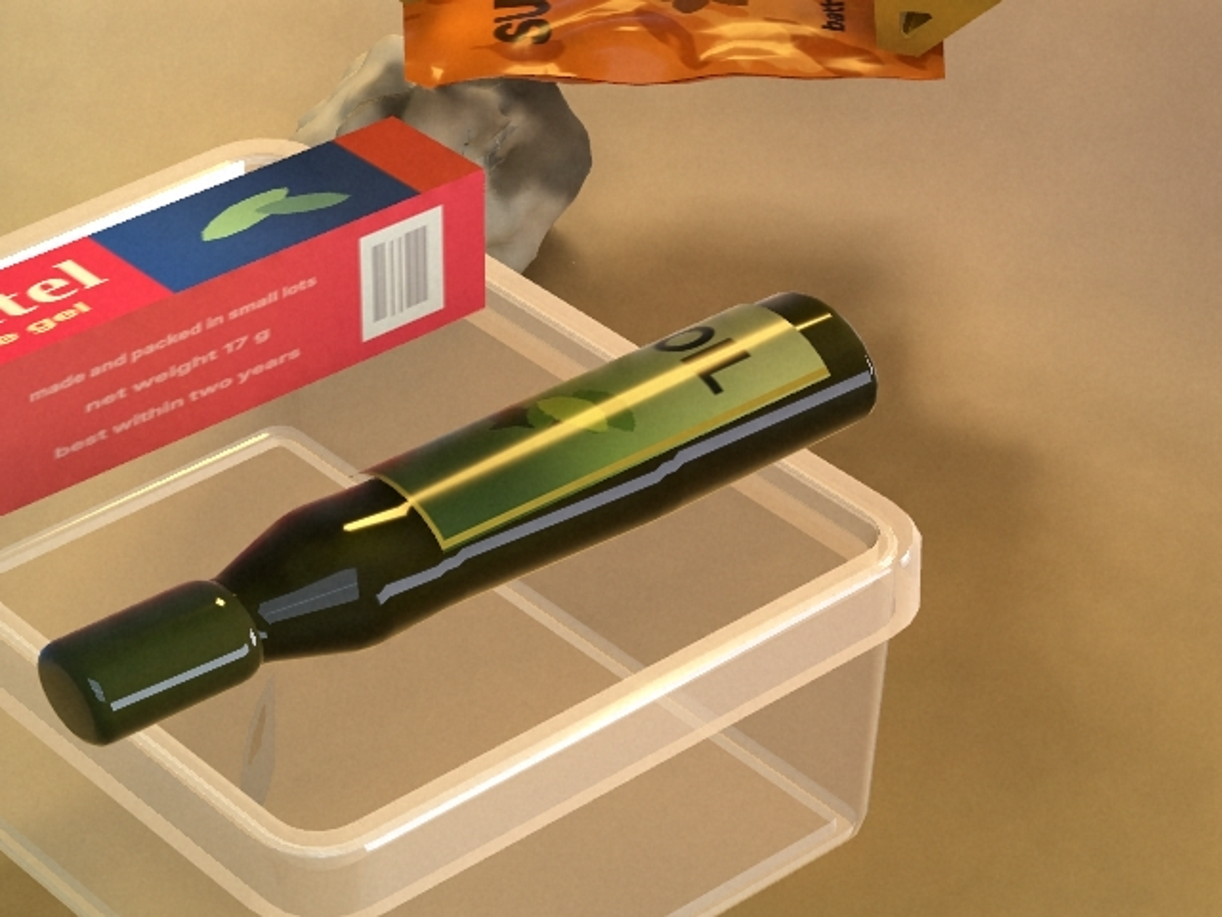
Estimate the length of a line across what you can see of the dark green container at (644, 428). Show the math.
Real span ≈ 2.1 cm
Edge pixels: (512, 405), (578, 552)
Apparent span = sqrt((578 - 512)^2 + (552 - 405)^2) = 161 px
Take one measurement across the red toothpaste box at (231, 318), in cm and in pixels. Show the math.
Real span ≈ 2.9 cm
Edge pixels: (180, 199), (267, 401)
Apparent span = sqrt((267 - 180)^2 + (401 - 199)^2) = 220 px
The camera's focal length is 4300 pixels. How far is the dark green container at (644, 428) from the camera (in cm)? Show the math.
Distance from the camera = focal length * real span / apparent span = 4300 * 2.1 / 161 = 56.1 cm
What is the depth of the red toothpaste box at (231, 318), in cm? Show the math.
Distance from the camera = focal length * real span / apparent span = 4300 * 2.9 / 220 = 56.7 cm
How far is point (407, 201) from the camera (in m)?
0.567
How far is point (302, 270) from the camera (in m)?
0.559
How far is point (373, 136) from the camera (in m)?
0.581
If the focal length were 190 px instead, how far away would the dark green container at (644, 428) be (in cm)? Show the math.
Distance from the camera = focal length * real span / apparent span = 190 * 2.1 / 161 = 2.5 cm
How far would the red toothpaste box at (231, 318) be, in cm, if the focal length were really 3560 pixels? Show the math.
Distance from the camera = focal length * real span / apparent span = 3560 * 2.9 / 220 = 46.9 cm
